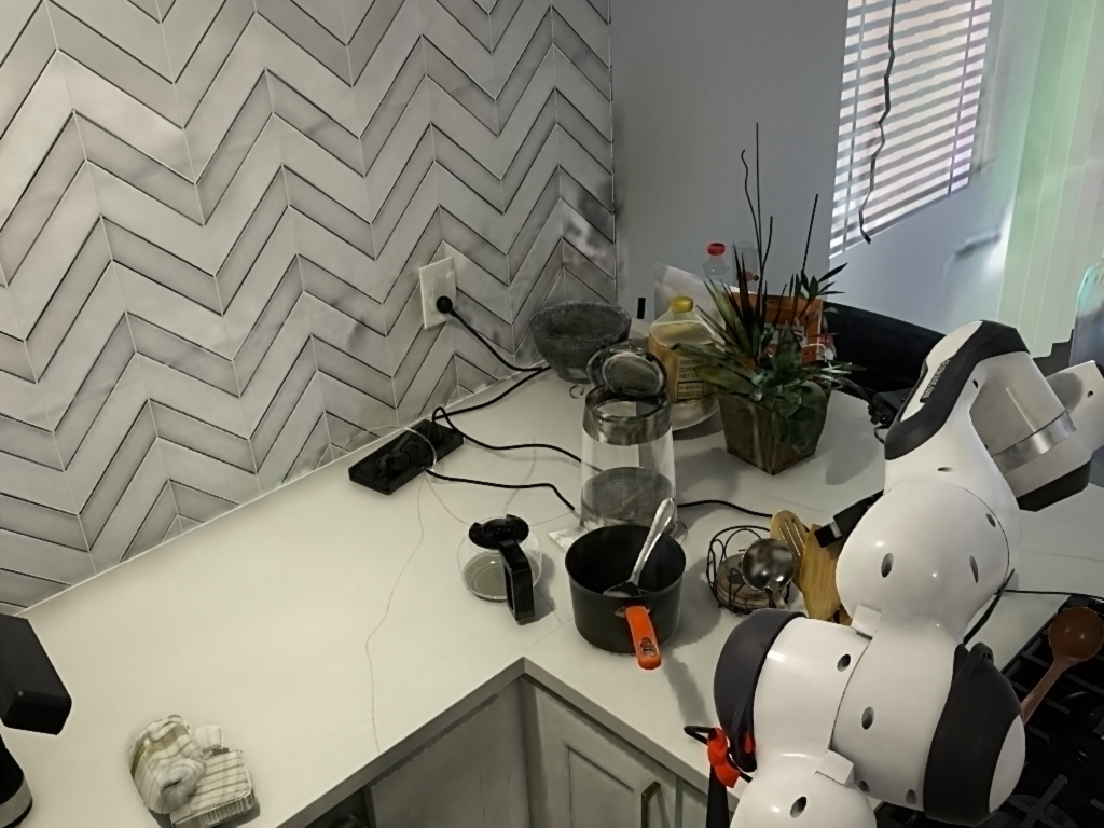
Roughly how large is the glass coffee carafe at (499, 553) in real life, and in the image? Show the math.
Real size: about 13.4 cm
Edge pixels: (499, 515), (499, 603)
Apparent size = 603 - 515 = 88 px
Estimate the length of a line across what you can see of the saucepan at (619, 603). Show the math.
Real size: about 19.3 cm
Edge pixels: (614, 653), (629, 524)
Apparent size = sqrt((629 - 614)^2 + (653 - 524)^2) = 130 px
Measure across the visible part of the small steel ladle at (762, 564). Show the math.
Real size: about 6.6 cm
Edge pixels: (740, 564), (796, 564)
Apparent size = 796 - 740 = 56 px
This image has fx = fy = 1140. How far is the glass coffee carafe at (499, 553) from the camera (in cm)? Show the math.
Distance = focal length * real size / apparent size = 1140 * 13.4 / 88 = 173.6 cm
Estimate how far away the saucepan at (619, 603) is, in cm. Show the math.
Distance = focal length * real size / apparent size = 1140 * 19.3 / 130 = 169.2 cm
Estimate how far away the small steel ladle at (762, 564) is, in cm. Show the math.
Distance = focal length * real size / apparent size = 1140 * 6.6 / 56 = 134.4 cm
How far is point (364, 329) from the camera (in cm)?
201.8
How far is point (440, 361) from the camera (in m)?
2.172
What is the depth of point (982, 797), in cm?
73.2
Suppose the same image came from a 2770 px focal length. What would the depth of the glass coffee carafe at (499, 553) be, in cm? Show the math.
Distance = focal length * real size / apparent size = 2770 * 13.4 / 88 = 421.8 cm
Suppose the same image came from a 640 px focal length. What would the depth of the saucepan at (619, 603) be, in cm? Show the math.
Distance = focal length * real size / apparent size = 640 * 19.3 / 130 = 95.0 cm
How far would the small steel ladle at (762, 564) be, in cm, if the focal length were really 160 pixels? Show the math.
Distance = focal length * real size / apparent size = 160 * 6.6 / 56 = 18.9 cm
